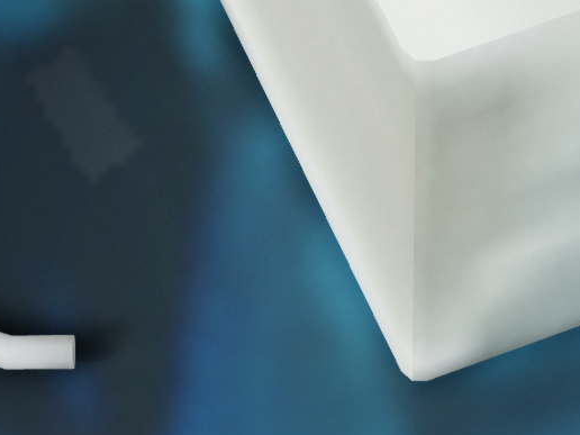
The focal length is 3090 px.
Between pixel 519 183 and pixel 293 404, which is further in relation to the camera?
pixel 293 404

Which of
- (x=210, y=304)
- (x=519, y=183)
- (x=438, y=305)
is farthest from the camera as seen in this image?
(x=210, y=304)

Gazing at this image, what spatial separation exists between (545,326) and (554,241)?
35 mm

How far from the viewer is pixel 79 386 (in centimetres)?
49.0

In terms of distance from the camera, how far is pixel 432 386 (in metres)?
0.49

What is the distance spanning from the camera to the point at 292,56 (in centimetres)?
46.7

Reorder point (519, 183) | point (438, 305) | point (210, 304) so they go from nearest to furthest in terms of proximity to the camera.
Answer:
1. point (519, 183)
2. point (438, 305)
3. point (210, 304)

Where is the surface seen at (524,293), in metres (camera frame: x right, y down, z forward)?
(0.036, 0.012, 0.469)

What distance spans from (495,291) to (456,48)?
0.09 meters

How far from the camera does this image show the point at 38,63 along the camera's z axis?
512mm

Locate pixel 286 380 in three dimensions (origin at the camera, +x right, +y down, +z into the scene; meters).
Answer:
(-0.001, 0.026, 0.489)

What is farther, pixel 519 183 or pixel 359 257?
pixel 359 257

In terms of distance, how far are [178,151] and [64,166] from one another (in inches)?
0.74

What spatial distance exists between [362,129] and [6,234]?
88 mm

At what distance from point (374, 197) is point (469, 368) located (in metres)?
0.05

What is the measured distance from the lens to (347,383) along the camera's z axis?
1.602 ft

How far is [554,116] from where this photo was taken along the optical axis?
41.1 centimetres

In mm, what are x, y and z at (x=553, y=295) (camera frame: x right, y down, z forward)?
(40, 12, 474)

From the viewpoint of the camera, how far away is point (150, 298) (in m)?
0.49

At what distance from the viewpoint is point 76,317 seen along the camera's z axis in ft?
1.62

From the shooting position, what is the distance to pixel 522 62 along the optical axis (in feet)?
1.29

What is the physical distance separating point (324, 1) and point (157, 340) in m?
0.09
